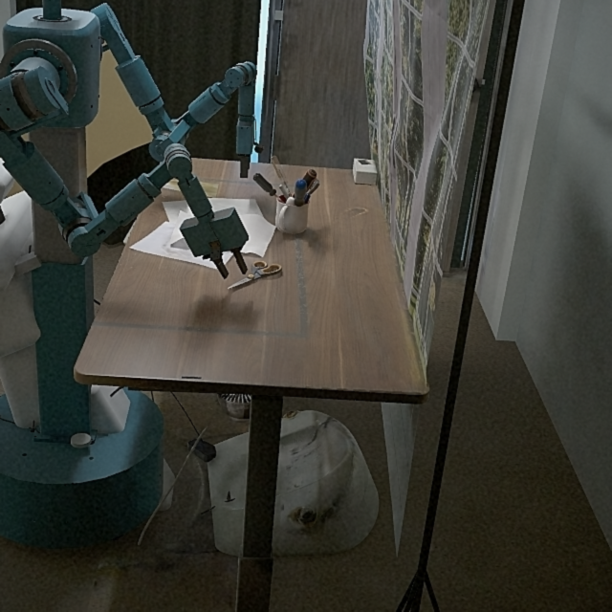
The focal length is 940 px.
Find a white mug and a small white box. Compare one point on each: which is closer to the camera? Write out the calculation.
White mug: at (292, 218), depth ≈ 269.2 cm
Small white box: at (362, 169), depth ≈ 315.4 cm
Depths: 269.2 < 315.4
Answer: white mug
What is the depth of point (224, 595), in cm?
261.4
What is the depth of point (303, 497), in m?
2.815
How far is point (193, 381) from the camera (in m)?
1.956
